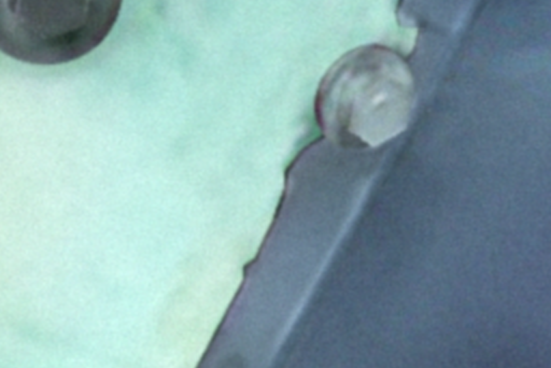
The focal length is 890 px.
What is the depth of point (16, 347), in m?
0.222
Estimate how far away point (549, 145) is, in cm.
19.9
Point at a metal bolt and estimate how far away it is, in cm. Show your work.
Position in the image: (354, 85)
Endpoints: (314, 95), (413, 95)
Size in pixels = 413 - 314 = 99 px
True size: about 2.4 cm
Distance = focal length * true size / size in pixels = 890 * 2.4 / 99 = 21.6 cm
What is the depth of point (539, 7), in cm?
20.9
